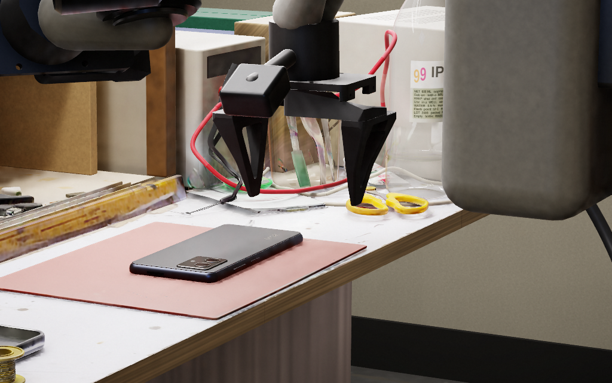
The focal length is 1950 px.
Between the yellow scissors near (390, 198) and the red mat near (88, 270), which is nearer the lens?
the red mat
distance from camera to the red cable near (386, 57)?
1.80 m
how far away is the smartphone near (275, 248) from the camera in this shot
1.61 m
farther from camera: the spot at (185, 224) or the spot at (518, 55)?
the spot at (185, 224)
